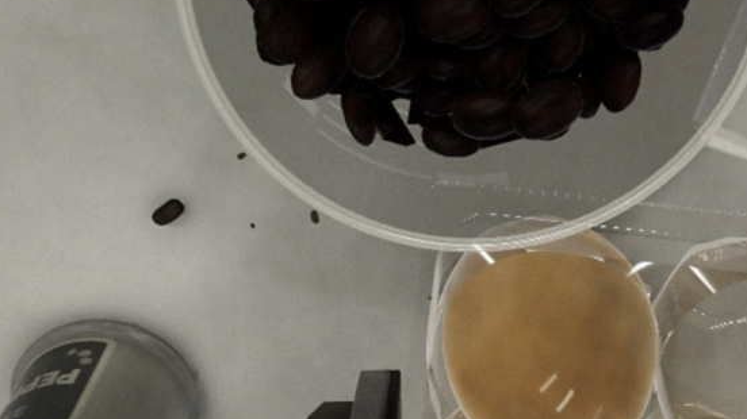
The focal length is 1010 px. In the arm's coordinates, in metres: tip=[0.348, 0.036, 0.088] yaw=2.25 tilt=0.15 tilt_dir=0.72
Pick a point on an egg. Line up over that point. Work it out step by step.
Egg: pixel (555, 349)
Going straight down, the gripper lands at: (579, 355)
Gap right in the picture ≈ -0.004 m
Gap up in the picture ≈ 0.001 m
Picture right, in the arm's axes = (cos(yaw), sin(yaw)) = (cos(2.25), sin(2.25)) = (-0.628, 0.778)
Picture up, in the arm's axes = (-sin(yaw), cos(yaw)) = (-0.778, -0.628)
Move = gap right × picture right + gap up × picture up = -0.004 × (-0.628, 0.778) + 0.001 × (-0.778, -0.628) = (0.002, -0.004) m
Goal = tip + move = (0.348, 0.036) + (0.002, -0.004) = (0.350, 0.032) m
Length of the move = √(0.002² + (-0.004)²) = 0.004 m
Lined up already (within 0.02 m)? 0.004 < 0.02, so yes
